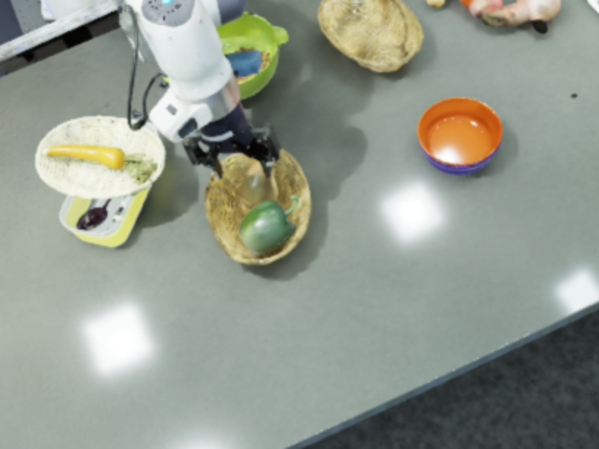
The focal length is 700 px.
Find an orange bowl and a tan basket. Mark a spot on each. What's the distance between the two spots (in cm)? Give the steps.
Orange bowl: at (467, 145), depth ≈ 121.7 cm
Tan basket: at (343, 33), depth ≈ 140.6 cm
Difference in the image plane ≈ 31.0 cm
Depth difference = 140.6 − 121.7 = 18.9 cm
Total distance = √(difference in the image plane² + depth difference²) = √(31.0² + 18.9²) = 36.3 cm
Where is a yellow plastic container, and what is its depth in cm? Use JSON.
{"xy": [128, 215], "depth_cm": 121.9}
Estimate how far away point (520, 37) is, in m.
1.338
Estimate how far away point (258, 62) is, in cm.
103.9
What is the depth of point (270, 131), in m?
1.039
